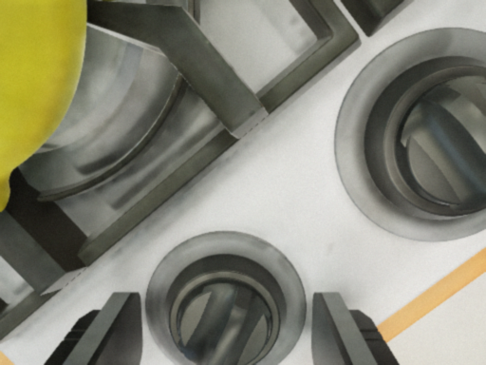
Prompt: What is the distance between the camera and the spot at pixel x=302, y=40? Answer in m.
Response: Estimated at 0.116 meters.

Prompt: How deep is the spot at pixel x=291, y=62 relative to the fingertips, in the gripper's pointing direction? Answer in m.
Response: I'd say 0.011 meters.

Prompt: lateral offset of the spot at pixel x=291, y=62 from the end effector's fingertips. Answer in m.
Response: From here, 0.018 meters to the right.

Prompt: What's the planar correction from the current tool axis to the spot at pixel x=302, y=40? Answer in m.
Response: It's 0.021 meters to the right and 0.080 meters up in the gripper's frame.

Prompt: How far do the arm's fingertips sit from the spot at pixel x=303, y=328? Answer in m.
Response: It's 0.026 meters.

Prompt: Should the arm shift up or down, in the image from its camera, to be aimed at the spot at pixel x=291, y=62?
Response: Up in the wrist-cam view.

